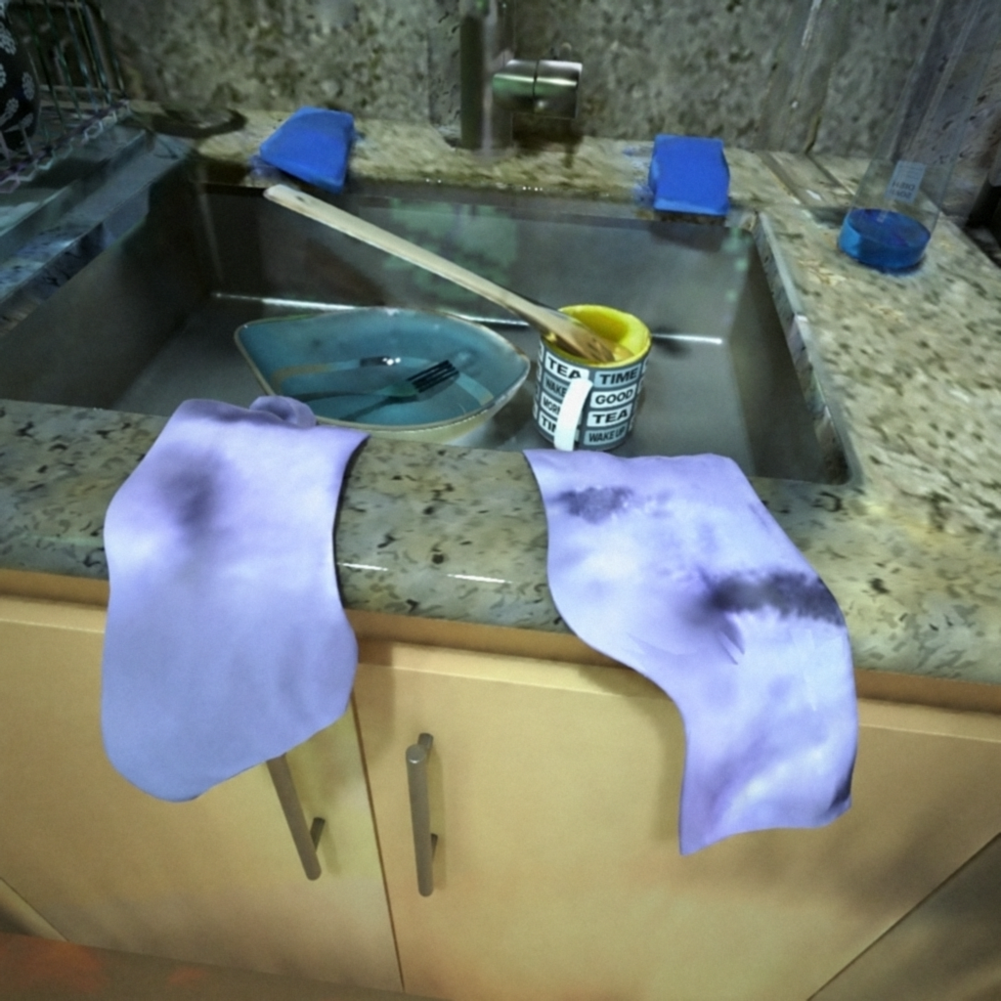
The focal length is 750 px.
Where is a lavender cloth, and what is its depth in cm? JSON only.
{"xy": [191, 567], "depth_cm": 31.6}
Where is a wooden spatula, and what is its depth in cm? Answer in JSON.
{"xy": [572, 339], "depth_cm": 56.2}
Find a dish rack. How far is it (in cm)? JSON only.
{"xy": [56, 185], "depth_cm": 59.9}
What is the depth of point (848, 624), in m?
0.313
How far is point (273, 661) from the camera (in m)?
0.320
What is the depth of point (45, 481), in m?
0.352
